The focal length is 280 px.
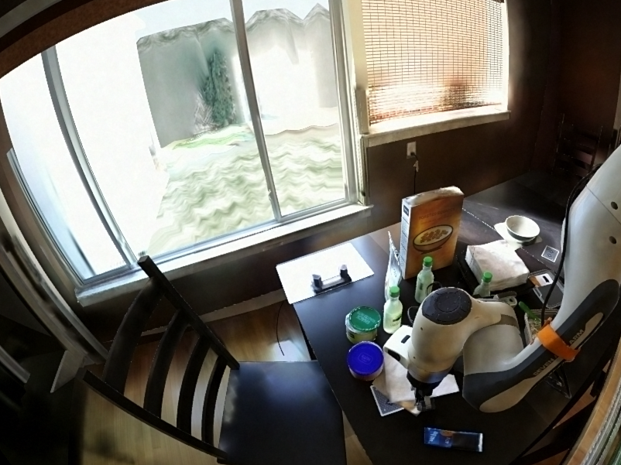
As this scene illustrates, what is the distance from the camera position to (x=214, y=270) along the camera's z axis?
5.170 feet

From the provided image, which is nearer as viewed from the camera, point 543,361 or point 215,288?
point 543,361

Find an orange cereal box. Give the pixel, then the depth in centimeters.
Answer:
(432,217), 77.4 centimeters

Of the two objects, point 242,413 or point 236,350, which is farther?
point 236,350

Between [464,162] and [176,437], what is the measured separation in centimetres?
229.0

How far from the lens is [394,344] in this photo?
1.538 ft

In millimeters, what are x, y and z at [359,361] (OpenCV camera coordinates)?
(112, 311, 621)

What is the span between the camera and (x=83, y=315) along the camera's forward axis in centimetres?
137.6

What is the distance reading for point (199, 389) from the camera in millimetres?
1375

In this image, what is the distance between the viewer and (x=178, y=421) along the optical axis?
598 mm

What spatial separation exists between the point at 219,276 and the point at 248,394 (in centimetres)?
84.0

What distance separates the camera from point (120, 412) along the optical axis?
1212 mm

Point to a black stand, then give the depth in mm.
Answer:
(344, 258), 1031 mm

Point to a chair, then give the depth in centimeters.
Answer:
[288,400], 86.9 centimeters

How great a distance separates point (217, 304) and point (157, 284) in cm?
106.2

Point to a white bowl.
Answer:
(523, 230)

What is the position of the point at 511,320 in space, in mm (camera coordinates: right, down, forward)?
(292, 138, 329)

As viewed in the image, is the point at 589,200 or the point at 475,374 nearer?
the point at 589,200

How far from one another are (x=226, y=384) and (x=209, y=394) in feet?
2.30

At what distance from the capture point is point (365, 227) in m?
1.83

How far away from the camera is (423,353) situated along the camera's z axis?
37.1cm
